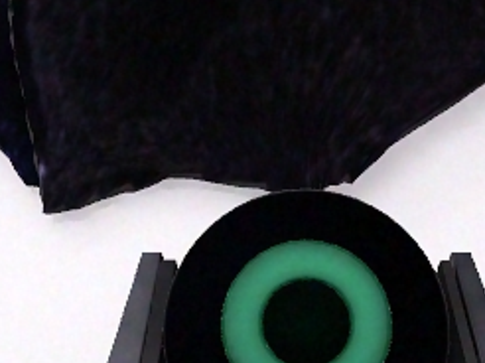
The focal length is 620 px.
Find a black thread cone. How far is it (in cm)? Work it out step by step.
Location: (251, 320)
Endpoints: (164, 334), (449, 334)
Size in the image = 449 − 164 = 285 px
Physical size ≈ 5.1 cm
Depth = focal length × physical size / size in the image = 620 × 5.1 / 285 = 11.1 cm
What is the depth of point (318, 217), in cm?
11.5
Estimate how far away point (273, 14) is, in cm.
28.5
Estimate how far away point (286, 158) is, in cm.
29.3
